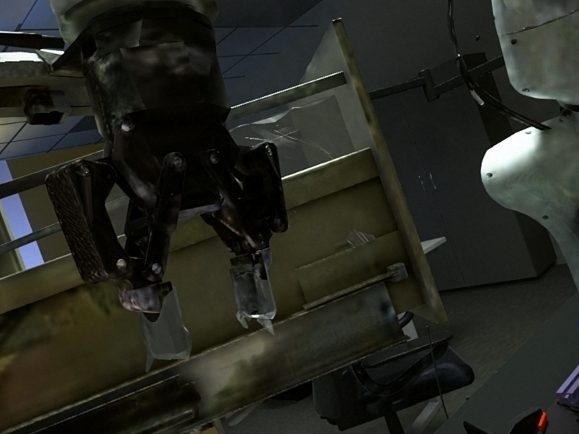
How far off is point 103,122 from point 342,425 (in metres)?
1.890

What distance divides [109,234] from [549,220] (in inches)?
26.33

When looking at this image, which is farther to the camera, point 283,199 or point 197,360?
point 197,360

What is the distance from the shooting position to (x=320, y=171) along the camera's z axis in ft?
1.654

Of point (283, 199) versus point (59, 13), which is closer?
point (59, 13)

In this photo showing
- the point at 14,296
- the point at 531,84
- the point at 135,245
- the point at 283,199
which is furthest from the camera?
the point at 531,84

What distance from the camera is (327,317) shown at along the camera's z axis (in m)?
0.506

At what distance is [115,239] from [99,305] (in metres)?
0.254

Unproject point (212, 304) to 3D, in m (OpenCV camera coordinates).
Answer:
(-0.071, 0.080, 0.496)

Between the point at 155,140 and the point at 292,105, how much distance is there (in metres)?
0.545

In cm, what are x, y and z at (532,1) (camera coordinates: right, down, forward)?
(29.8, -26.4, 65.0)

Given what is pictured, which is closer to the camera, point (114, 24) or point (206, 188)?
point (114, 24)

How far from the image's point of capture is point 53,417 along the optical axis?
0.475 m

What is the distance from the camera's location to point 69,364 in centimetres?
48.0

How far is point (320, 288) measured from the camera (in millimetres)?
506

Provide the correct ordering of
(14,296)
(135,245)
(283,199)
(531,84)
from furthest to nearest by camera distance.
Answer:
(531,84) → (14,296) → (283,199) → (135,245)

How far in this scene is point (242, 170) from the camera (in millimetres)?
343

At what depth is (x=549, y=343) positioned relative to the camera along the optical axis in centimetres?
107.7

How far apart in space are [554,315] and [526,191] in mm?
609

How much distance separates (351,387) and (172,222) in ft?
5.471

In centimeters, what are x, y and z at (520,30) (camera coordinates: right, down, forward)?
(29.3, -23.7, 67.4)

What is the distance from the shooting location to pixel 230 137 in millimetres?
323

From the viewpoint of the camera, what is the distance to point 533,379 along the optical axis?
95.7 cm
